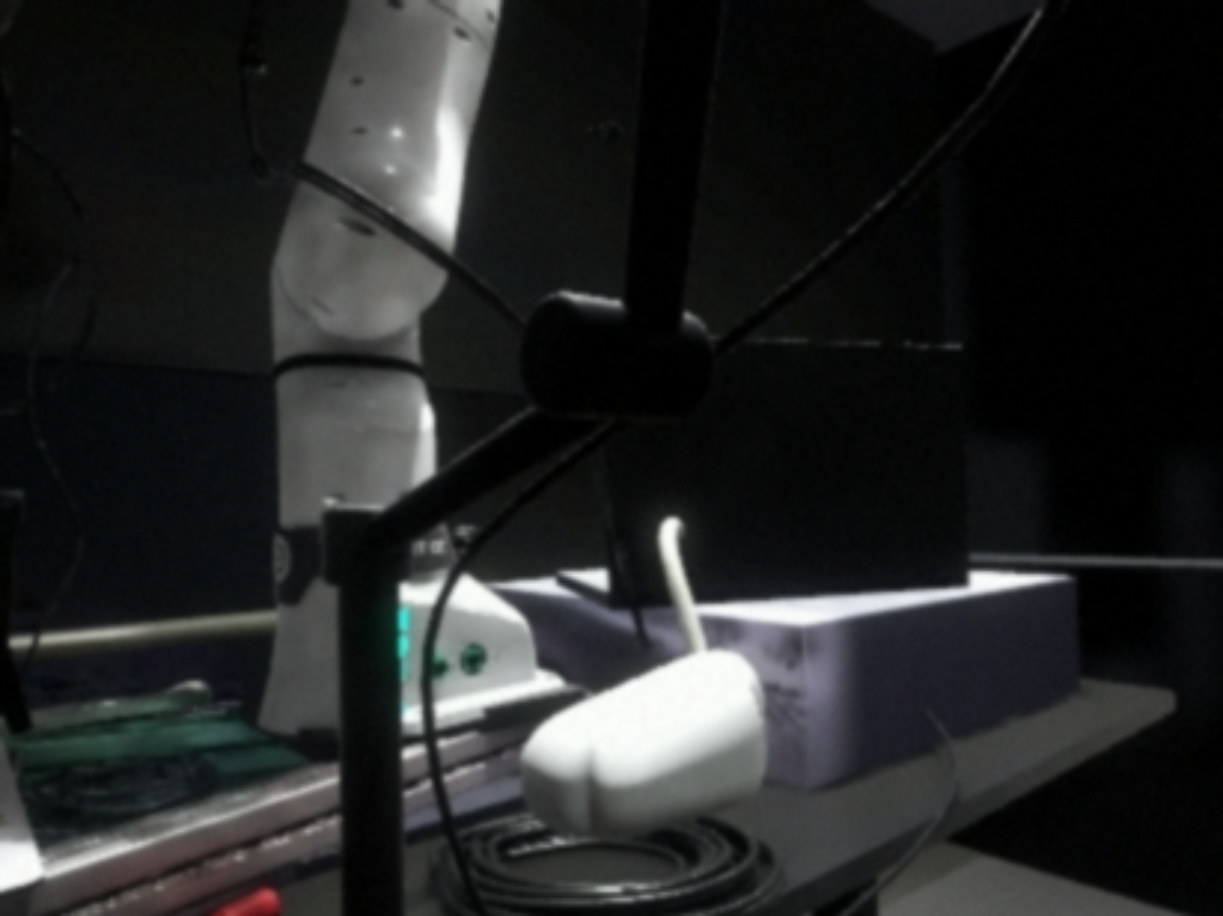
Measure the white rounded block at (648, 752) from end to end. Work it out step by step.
Real size: about 15.2 cm
Edges: (524, 794), (764, 714)
Size in pixels = sqrt((764 - 524)^2 + (794 - 714)^2) = 253 px
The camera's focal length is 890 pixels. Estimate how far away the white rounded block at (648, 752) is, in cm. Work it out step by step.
Depth = focal length * real size / size in pixels = 890 * 15.2 / 253 = 53.5 cm
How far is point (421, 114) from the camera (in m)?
0.640
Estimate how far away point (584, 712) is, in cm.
54.0
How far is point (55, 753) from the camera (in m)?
0.638
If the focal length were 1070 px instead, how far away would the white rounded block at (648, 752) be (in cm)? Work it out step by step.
Depth = focal length * real size / size in pixels = 1070 * 15.2 / 253 = 64.3 cm
